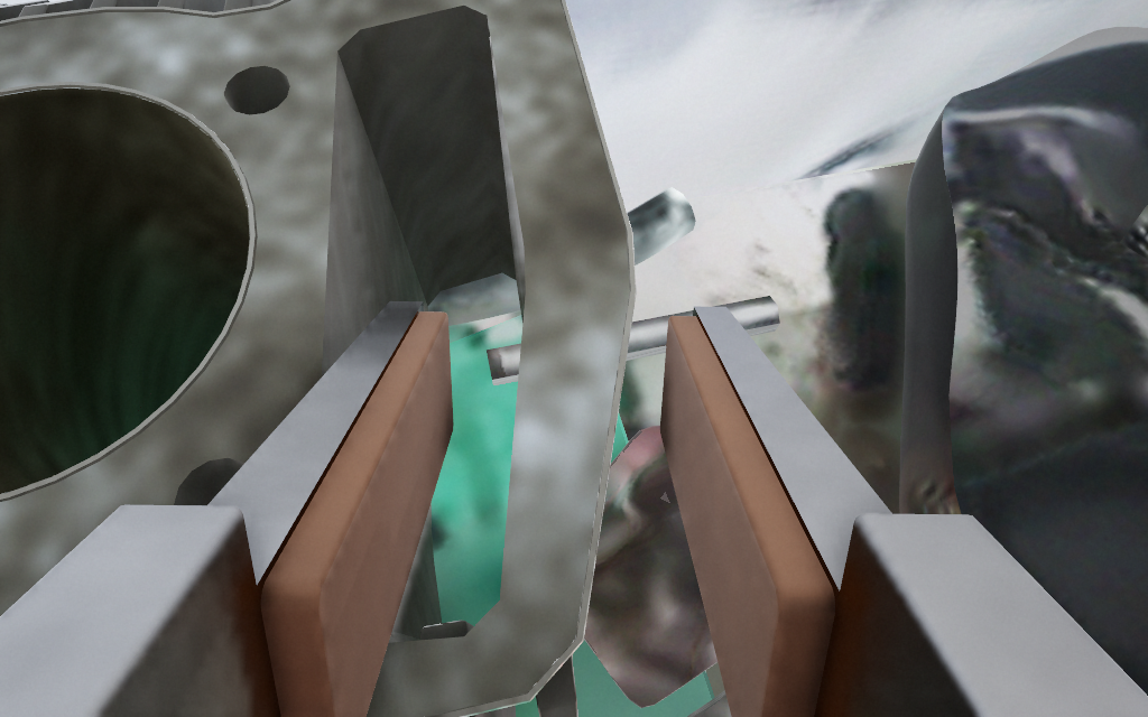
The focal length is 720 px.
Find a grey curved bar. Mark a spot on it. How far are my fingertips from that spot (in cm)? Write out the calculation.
Where the fingertips would meet: pixel (557, 372), depth ≈ 8.4 cm
Grey curved bar: pixel (649, 226), depth ≈ 19.1 cm
Forward = object depth - fingertip depth = 19.1 - 8.4 = 10.7 cm
Right of the fingertips ≈ 2.2 cm
Down from the fingertips ≈ -3.7 cm
Distance = √(forward² + right² + down²) = √(10.7² + 2.2² + (-3.7)²) = 11.5 cm
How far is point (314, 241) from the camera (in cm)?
8.4
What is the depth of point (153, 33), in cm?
9.7
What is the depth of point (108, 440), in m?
0.143
